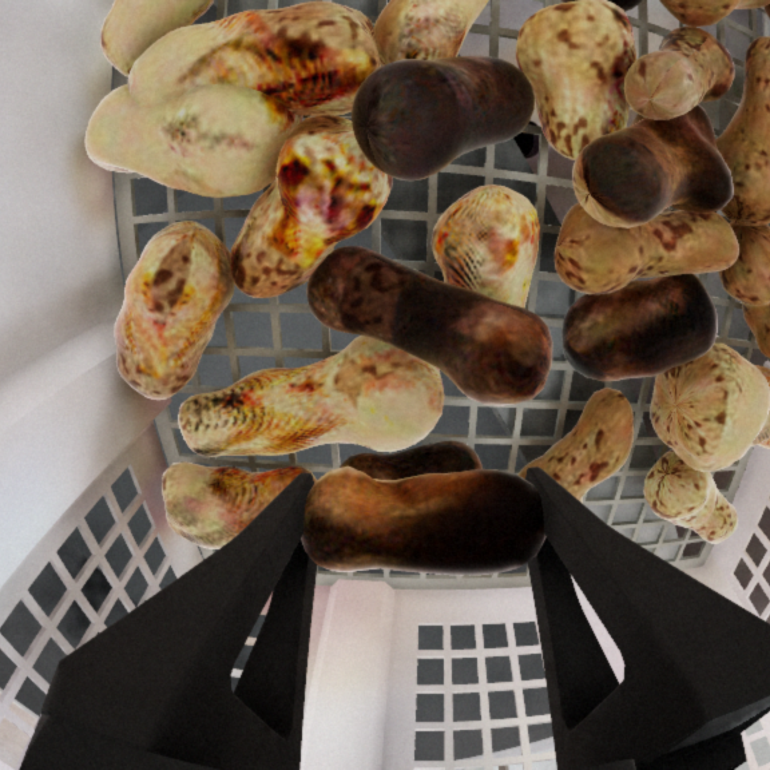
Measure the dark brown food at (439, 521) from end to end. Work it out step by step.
Actual span ≈ 5.2 cm
Opposite edges: (303, 519), (544, 523)
Span in pixels = sqrt((544 - 303)^2 + (523 - 519)^2) = 241 px
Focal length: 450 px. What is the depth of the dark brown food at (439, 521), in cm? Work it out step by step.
Distance = focal length * actual span / span in pixels = 450 * 5.2 / 241 = 9.7 cm
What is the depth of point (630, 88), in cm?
8.5
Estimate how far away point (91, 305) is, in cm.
12.7
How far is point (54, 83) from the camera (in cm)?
8.5
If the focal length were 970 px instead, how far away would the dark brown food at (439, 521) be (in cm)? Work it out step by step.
Distance = focal length * actual span / span in pixels = 970 * 5.2 / 241 = 20.9 cm
